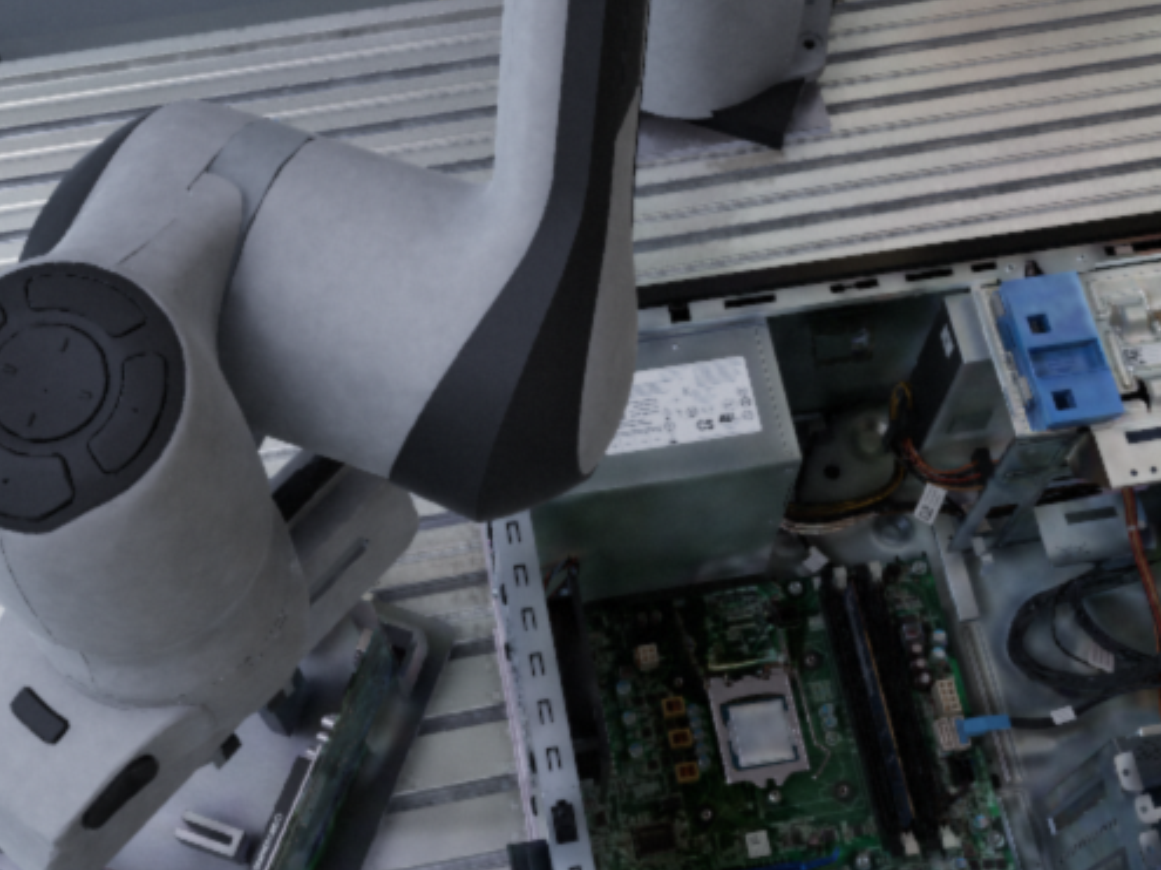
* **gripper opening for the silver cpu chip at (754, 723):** 1.3 inches
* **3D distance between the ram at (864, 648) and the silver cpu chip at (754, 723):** 2.8 inches
